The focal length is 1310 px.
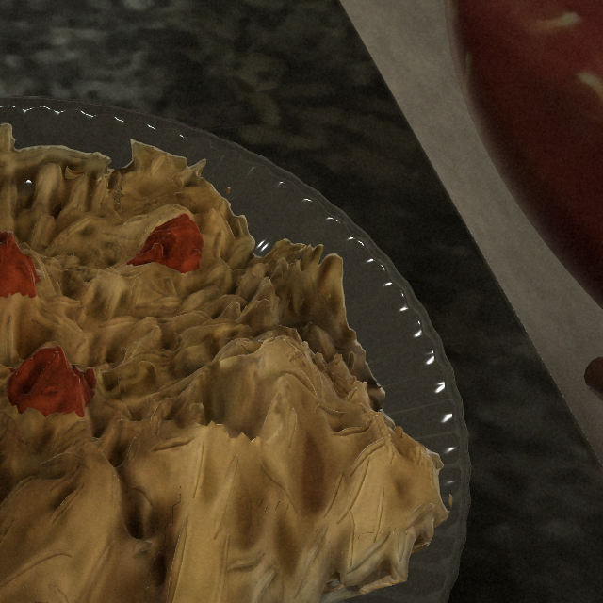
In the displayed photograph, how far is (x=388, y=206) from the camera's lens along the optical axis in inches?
15.76

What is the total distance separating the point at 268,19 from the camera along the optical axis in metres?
0.45

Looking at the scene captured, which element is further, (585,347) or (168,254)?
(585,347)

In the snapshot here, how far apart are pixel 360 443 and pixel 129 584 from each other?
6.1 cm

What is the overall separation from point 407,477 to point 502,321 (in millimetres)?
98

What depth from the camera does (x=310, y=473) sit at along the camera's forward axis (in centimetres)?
28.4

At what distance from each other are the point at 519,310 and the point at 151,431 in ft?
4.89

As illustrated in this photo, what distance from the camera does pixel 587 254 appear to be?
2.457 feet

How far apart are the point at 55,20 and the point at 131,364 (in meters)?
0.18

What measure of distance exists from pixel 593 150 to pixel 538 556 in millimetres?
502

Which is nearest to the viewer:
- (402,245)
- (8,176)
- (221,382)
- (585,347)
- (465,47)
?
(221,382)

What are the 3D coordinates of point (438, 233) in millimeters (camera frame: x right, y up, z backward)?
(41, 21, -395)

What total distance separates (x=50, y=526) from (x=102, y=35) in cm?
22.1

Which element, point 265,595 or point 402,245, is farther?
point 402,245

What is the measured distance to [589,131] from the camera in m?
0.80

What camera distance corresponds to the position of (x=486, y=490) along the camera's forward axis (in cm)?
33.7

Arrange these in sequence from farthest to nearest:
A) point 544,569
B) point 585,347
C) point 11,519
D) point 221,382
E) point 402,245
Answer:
point 585,347 > point 402,245 > point 544,569 > point 221,382 > point 11,519

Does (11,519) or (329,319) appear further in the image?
(329,319)

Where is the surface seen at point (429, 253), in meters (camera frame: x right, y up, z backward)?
(0.038, 0.014, -0.389)

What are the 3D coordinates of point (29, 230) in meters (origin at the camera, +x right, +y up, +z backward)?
(-0.072, 0.019, -0.349)

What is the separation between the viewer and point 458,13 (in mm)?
875

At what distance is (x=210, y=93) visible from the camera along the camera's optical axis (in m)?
0.42

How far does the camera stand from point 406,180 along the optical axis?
0.41m
